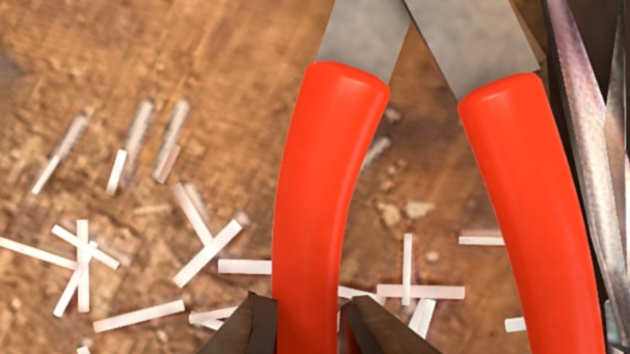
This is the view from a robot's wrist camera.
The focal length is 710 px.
How far is the orange handled wire cutters at (449, 14) located from the spot at pixel (364, 37), in cm?
Answer: 1.3 cm
distance from camera to the spot at pixel (538, 349), in cm?
Answer: 10.8 cm
At what distance from the camera does the orange handled wire cutters at (449, 14) appear, in cm?
Answer: 10.6 cm
How far off is the spot at pixel (489, 43) from whoever took this picture, in cm?
Answer: 10.6 cm
How far apart are the spot at pixel (362, 151) and the spot at pixel (550, 237) in real space, point to point, in cm?
Answer: 3.0 cm
